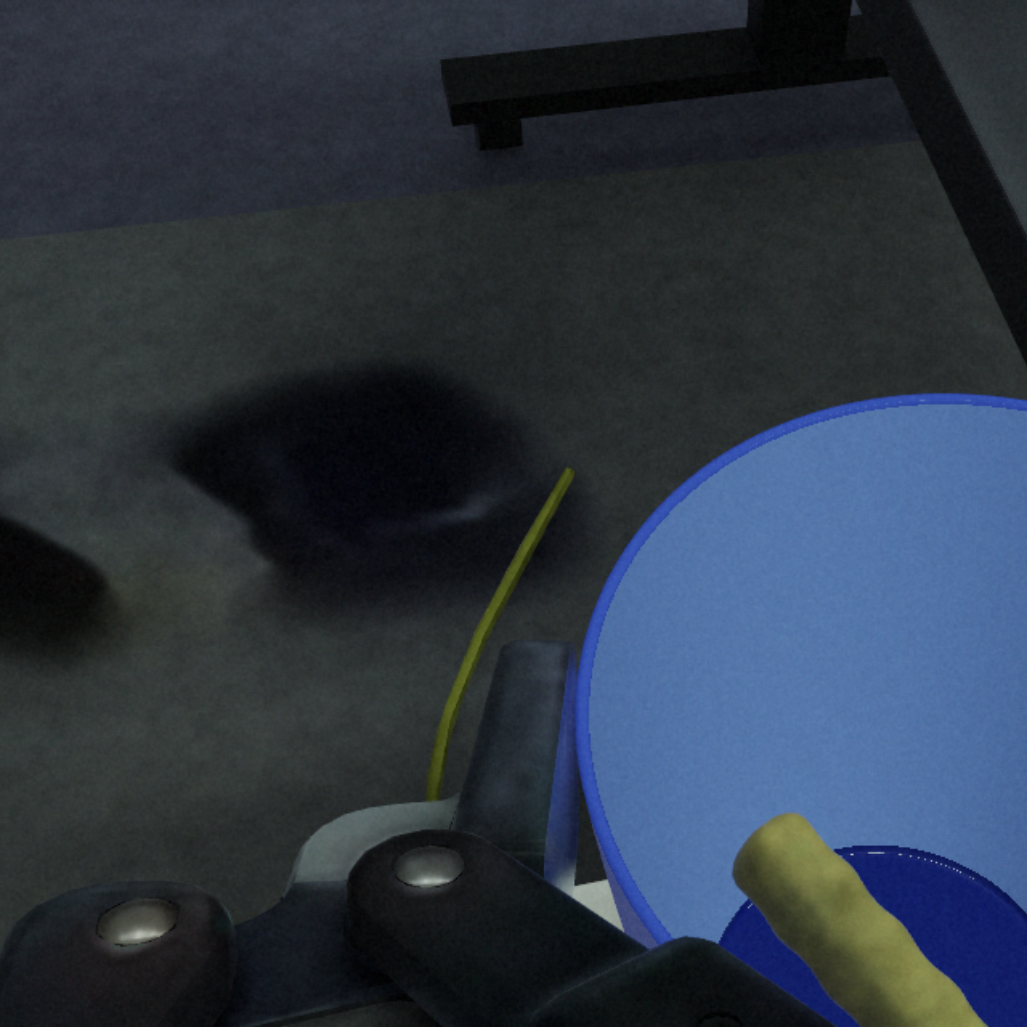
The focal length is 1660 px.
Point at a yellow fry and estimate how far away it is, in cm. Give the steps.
Position in the image: (876, 957)
Edge pixels: (816, 977), (888, 913)
Size in the image = sqrt((888 - 816)^2 + (977 - 913)^2) = 96 px
Real size: about 1.2 cm
Depth = focal length * real size / size in the image = 1660 * 1.2 / 96 = 20.8 cm
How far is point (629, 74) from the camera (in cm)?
144.9
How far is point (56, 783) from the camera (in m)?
1.093
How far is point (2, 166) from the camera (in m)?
1.460
